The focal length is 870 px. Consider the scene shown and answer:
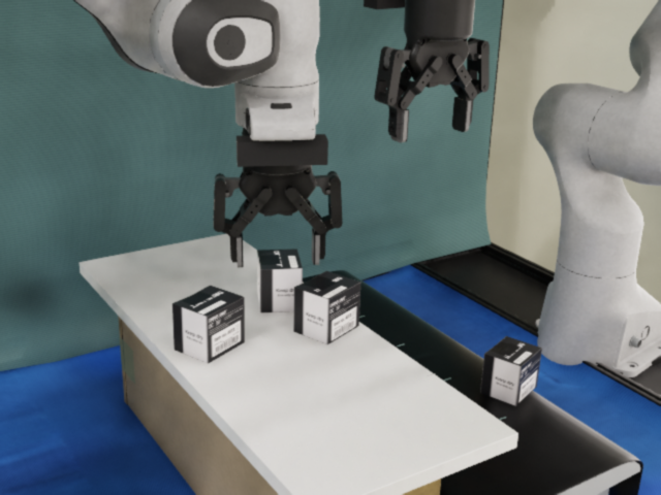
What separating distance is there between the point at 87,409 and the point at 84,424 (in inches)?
1.31

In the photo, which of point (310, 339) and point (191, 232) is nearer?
point (310, 339)

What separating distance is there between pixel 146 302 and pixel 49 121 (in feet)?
1.036

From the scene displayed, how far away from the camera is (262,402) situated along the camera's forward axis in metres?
0.814

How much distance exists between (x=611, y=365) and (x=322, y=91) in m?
0.596

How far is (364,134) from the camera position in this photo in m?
1.438

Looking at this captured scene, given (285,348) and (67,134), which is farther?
(67,134)

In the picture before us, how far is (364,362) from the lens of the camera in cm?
88.9

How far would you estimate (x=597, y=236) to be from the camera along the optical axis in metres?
1.186

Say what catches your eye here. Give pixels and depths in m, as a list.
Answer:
- black box (274,275): 0.971 m

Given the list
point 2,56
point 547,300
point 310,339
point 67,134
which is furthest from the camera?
point 547,300

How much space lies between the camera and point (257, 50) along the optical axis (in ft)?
2.710

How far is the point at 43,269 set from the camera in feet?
3.980

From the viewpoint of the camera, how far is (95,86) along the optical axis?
1169mm

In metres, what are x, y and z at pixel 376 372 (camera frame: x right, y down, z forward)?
(0.046, 0.125, 0.870)

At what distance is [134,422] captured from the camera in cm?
110.6

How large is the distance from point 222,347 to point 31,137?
1.486 feet

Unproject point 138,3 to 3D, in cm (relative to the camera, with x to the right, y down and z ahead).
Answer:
(-18.6, -23.7, 84.9)
